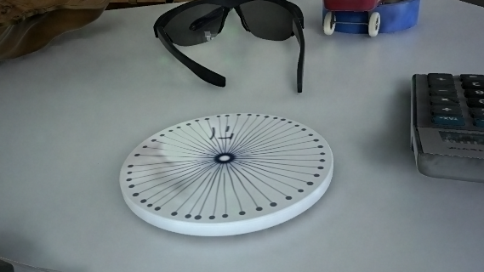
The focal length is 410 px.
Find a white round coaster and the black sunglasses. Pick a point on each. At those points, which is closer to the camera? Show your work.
White round coaster: at (209, 168), depth ≈ 19.3 cm
Black sunglasses: at (270, 11), depth ≈ 39.5 cm
Depths: 19.3 < 39.5
Closer: white round coaster
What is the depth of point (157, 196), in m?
0.176
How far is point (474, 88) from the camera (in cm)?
23.0
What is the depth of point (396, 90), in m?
0.273
